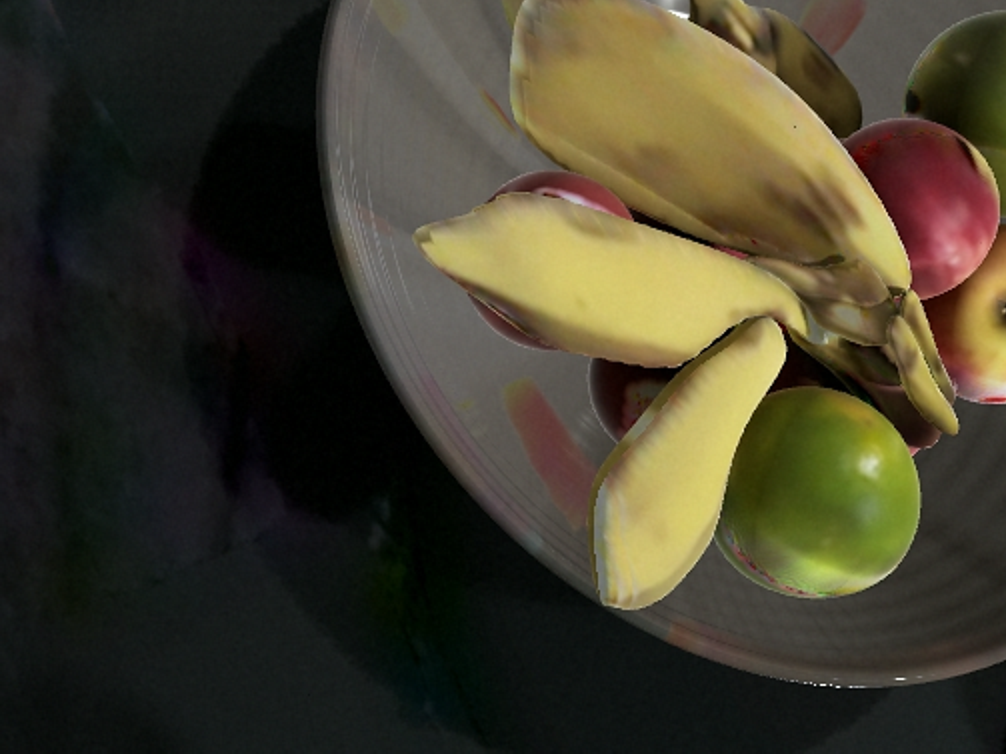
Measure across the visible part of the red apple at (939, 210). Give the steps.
Physical span ≈ 6.1 cm
Opposite edges: (899, 118), (968, 275)
Span in the image = √((968 − 899)² + (275 − 118)²) = 171 px
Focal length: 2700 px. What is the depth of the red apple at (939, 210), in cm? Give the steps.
Distance = focal length × physical span / span in the image = 2700 × 6.1 / 171 = 96.3 cm
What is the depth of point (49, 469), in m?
0.875
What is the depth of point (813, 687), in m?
0.971
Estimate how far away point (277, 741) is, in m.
0.875
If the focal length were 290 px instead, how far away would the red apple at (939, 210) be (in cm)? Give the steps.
Distance = focal length × physical span / span in the image = 290 × 6.1 / 171 = 10.3 cm
